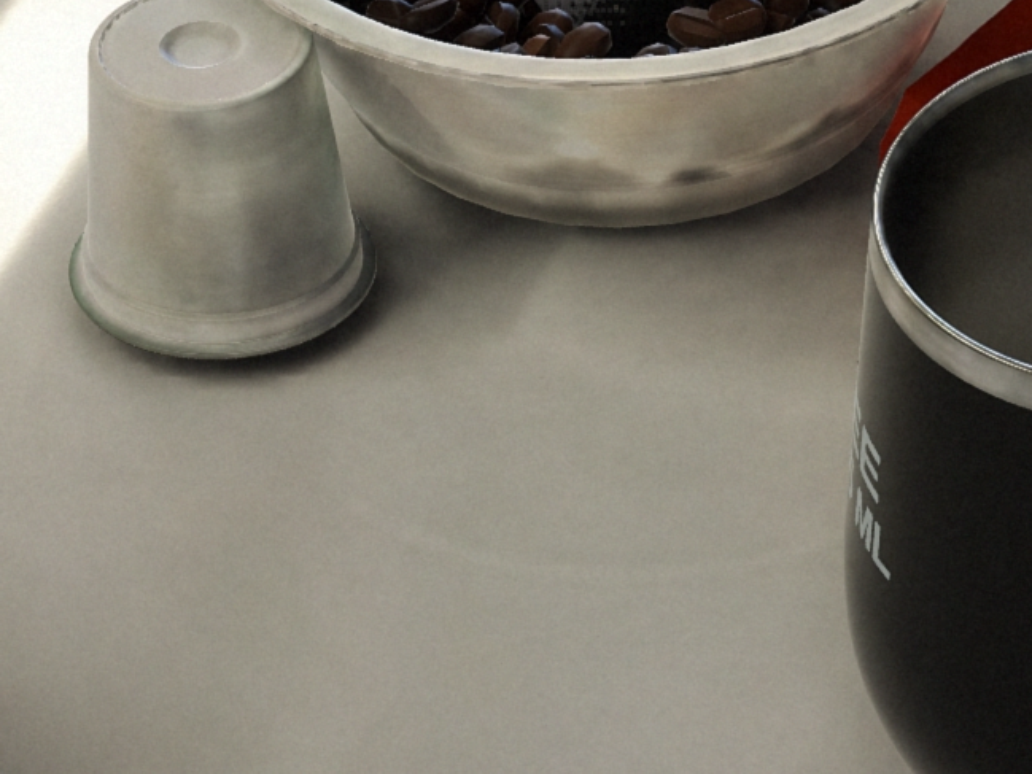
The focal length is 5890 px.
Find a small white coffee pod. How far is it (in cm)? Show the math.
Position in the image: (215, 267)
Opposite edges: (87, 208), (335, 136)
Size in the image = sqrt((335 - 87)^2 + (208 - 136)^2) = 258 px
Physical size: about 4.3 cm
Depth = focal length * physical size / size in the image = 5890 * 4.3 / 258 = 98.2 cm
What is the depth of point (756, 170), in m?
1.00
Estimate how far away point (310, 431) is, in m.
0.97
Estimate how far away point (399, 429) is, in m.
0.97
